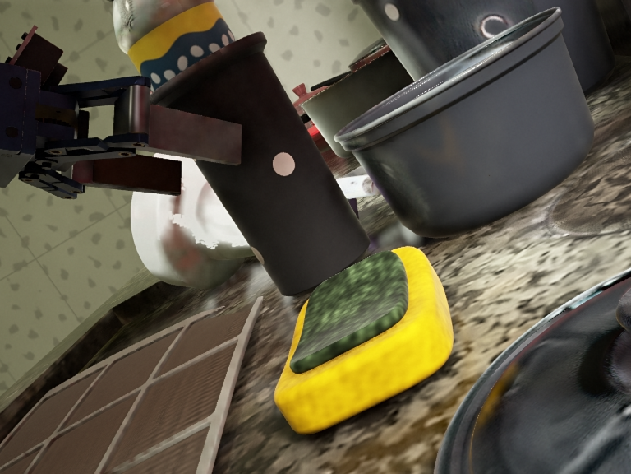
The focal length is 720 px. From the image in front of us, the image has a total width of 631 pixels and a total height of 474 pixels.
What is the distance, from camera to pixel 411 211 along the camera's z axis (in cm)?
37.2

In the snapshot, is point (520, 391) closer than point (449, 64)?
Yes

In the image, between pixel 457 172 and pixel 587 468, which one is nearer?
pixel 587 468

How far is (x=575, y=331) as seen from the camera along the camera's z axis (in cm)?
18.6

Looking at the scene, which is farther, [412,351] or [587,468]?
[412,351]

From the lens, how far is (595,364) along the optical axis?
0.537ft

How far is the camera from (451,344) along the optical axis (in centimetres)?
24.3

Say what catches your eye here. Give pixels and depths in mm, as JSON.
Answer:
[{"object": "dark open pot", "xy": [499, 153], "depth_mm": 335}]

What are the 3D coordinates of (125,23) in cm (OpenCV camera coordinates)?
(-10.4, -11.7, 39.7)

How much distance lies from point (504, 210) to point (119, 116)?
0.19m

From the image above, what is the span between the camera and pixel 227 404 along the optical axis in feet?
1.03

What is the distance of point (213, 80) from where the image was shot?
0.39 meters

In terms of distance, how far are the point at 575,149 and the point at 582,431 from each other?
22.8 centimetres

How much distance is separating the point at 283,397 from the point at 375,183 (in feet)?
0.57

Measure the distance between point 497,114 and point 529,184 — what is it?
0.125 ft

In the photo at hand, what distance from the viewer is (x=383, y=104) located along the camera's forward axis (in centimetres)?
44.7

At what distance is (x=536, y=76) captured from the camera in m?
0.33

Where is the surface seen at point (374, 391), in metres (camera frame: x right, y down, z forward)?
(0.019, 0.050, 0.232)
